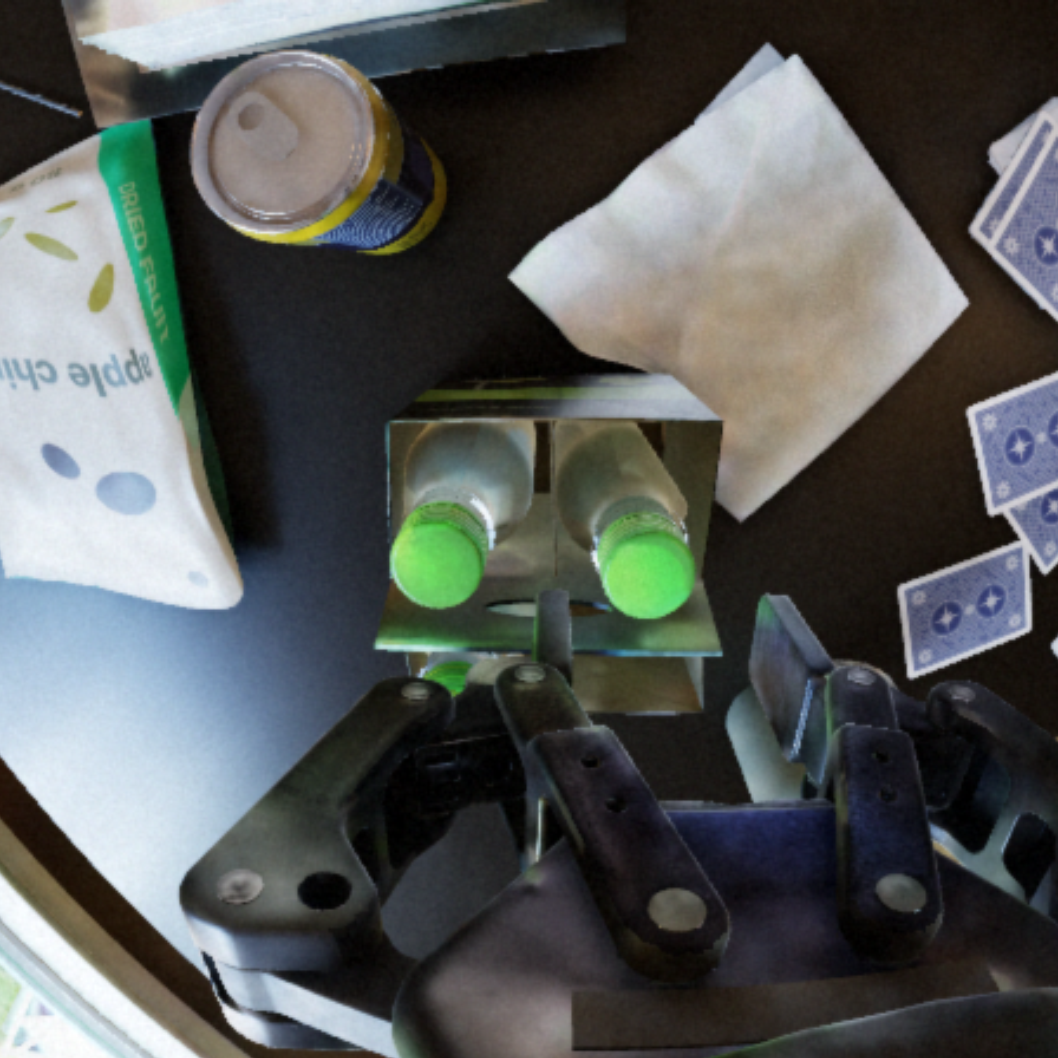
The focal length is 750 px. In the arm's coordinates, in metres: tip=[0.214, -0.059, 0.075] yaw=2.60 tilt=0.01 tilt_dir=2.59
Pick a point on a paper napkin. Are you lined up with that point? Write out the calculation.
Paper napkin: at (804, 227)
Spot straight below the gripper: (645, 580)
Gap right in the image: about 0.089 m
Gap up in the image: about 0.110 m
Image right, in the arm's axes = (cos(yaw), sin(yaw)) = (cos(2.60), sin(2.60)) = (-0.857, 0.516)
Image up, in the arm's axes = (-sin(yaw), cos(yaw)) = (-0.516, -0.857)
Move = gap right * image right + gap up * image up = 0.089 * (-0.857, 0.516) + 0.110 * (-0.516, -0.857) = (-0.133, -0.048) m
New position = tip + move = (0.214, -0.059) + (-0.133, -0.048) = (0.081, -0.107) m
Length of the move = sqrt((-0.133)^2 + (-0.048)^2) = 0.141 m
Lined up (within 0.02 m)? 0.141 >= 0.02, so no
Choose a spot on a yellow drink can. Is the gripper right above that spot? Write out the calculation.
Yellow drink can: at (268, 147)
Spot straight below the gripper: (645, 580)
Gap right in the image: about -0.106 m
Gap up in the image: about 0.116 m
Image right, in the arm's axes = (cos(yaw), sin(yaw)) = (cos(2.60), sin(2.60)) = (-0.857, 0.516)
Image up, in the arm's axes = (-sin(yaw), cos(yaw)) = (-0.516, -0.857)
Move = gap right * image right + gap up * image up = -0.106 * (-0.857, 0.516) + 0.116 * (-0.516, -0.857) = (0.031, -0.154) m
New position = tip + move = (0.214, -0.059) + (0.031, -0.154) = (0.245, -0.213) m
Length of the move = sqrt(0.031^2 + (-0.154)^2) = 0.157 m
Lined up (within 0.02 m)? 0.157 >= 0.02, so no
